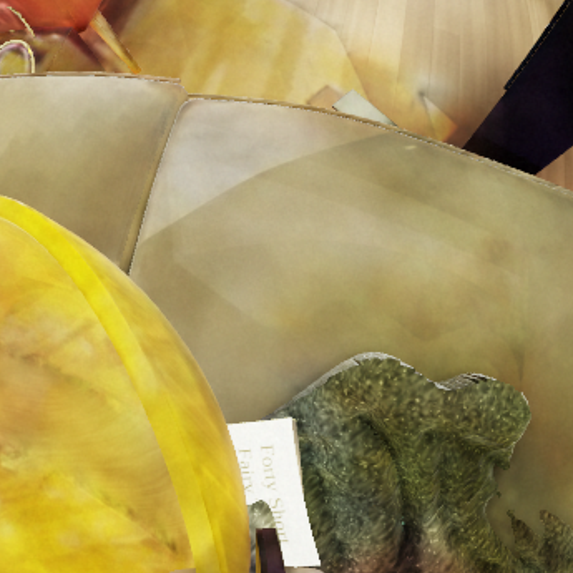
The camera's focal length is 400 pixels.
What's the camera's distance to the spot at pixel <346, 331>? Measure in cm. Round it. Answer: The camera is separated from the spot at pixel <346, 331> by 37 centimeters.
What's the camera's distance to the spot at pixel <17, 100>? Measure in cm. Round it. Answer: The distance from the camera to the spot at pixel <17, 100> is 43 centimeters.
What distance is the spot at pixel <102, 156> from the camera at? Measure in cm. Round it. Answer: From the lens, the spot at pixel <102, 156> is about 42 centimeters away.
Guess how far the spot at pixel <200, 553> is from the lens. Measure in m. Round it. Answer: The spot at pixel <200, 553> is at a depth of 0.08 meters.
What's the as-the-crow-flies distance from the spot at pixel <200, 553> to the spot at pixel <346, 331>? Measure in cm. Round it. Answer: The distance of the spot at pixel <200, 553> from the spot at pixel <346, 331> is about 30 centimeters.
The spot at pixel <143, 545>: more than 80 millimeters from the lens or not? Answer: Yes
